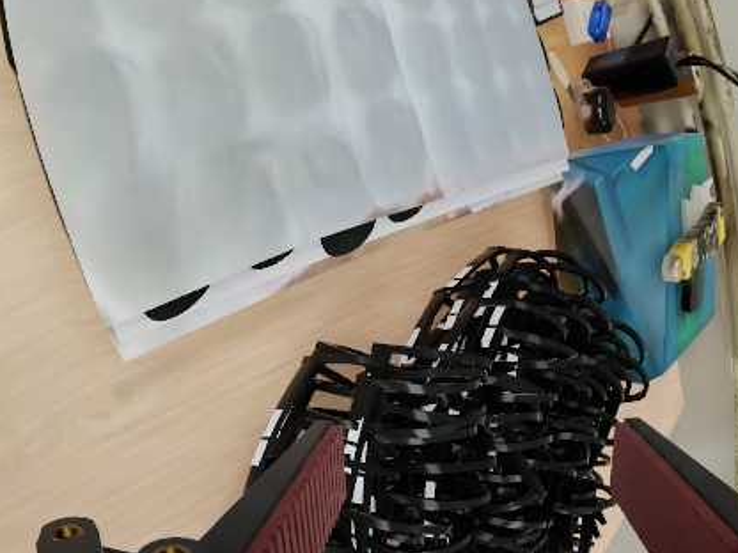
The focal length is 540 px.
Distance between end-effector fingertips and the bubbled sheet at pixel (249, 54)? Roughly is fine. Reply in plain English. Looks like 8 inches.
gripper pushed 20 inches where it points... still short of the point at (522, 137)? No.
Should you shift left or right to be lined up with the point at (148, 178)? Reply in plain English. Pretty sure it's left.
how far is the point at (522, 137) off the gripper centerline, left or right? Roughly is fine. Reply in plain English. Best guess: 2 inches to the right.
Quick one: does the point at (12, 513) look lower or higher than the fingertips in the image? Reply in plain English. In the image, the point at (12, 513) appears lower than the fingertips.
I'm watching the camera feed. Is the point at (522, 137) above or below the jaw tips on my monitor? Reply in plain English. The point at (522, 137) appears above the jaw tips in the image.
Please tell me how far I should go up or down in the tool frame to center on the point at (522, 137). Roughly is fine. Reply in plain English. It's 6 inches up in the gripper's frame.
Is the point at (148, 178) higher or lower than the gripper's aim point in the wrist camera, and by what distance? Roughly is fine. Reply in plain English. It's 3 inches up.
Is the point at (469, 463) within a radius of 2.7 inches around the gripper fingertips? No.
